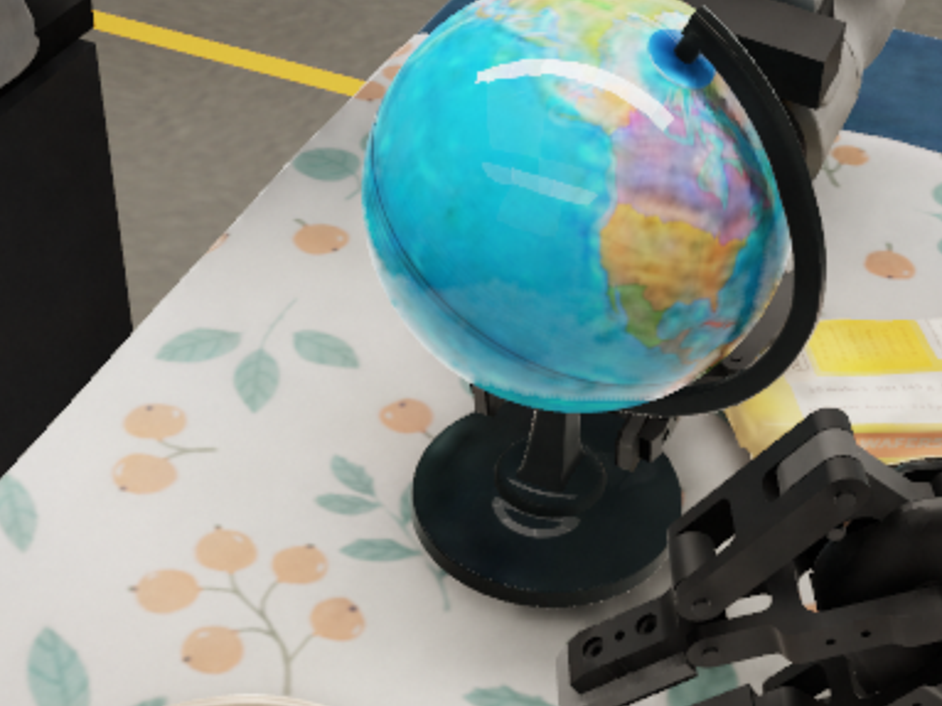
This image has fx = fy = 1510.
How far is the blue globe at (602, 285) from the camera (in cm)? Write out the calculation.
Real size ≈ 13.1 cm
Edge pixels: (400, 318), (826, 249)
Size in pixels = √((826 − 400)² + (318 − 249)²) = 432 px
Depth = focal length × real size ÷ size in pixels = 1510 × 13.1 ÷ 432 = 45.8 cm
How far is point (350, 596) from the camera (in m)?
0.54
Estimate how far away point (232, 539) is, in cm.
55.4
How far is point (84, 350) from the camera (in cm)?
88.8
